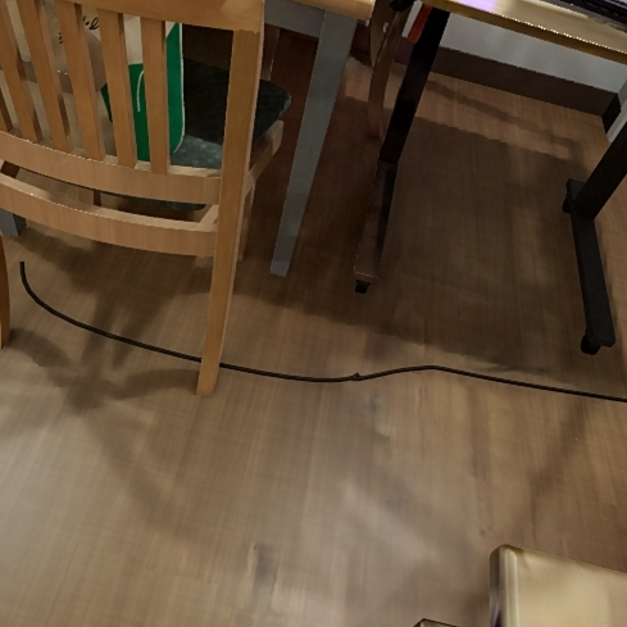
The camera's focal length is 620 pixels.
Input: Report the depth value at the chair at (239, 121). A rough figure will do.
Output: 0.8 meters
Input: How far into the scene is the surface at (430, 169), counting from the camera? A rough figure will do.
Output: 2.0 meters
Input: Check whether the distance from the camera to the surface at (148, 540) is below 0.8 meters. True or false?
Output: false
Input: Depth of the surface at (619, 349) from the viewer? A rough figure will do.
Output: 1.6 meters
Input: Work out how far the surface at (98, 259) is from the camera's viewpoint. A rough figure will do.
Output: 1.5 meters
